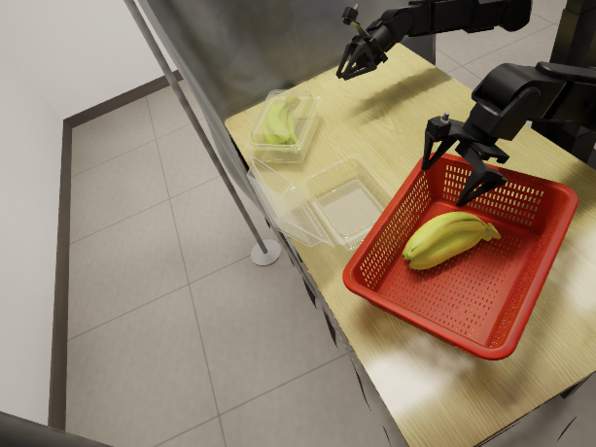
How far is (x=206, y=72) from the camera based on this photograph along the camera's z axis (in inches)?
42.43

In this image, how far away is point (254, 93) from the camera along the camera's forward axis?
47.11 inches

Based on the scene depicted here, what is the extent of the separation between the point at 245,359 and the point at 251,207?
765 mm

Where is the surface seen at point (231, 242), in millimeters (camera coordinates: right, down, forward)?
(-312, 89, 1903)

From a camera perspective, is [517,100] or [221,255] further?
[221,255]

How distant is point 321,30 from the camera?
3.723 ft

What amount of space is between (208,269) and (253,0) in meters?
1.170

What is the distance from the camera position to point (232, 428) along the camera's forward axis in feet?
4.560

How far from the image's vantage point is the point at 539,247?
2.249 ft

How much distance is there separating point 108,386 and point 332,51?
1.492 metres

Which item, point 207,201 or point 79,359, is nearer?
point 79,359

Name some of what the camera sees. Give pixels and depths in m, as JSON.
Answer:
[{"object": "clear plastic clamshell container", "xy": [273, 130], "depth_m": 0.973}, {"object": "red plastic basket", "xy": [554, 198], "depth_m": 0.685}]

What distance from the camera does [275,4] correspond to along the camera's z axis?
102.5 centimetres

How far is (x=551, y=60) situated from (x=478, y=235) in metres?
0.594

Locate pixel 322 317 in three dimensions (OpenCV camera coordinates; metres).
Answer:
(0.093, 0.362, 1.561)

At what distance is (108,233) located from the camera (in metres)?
2.149

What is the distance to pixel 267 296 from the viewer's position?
167.5cm

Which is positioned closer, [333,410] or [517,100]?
[517,100]
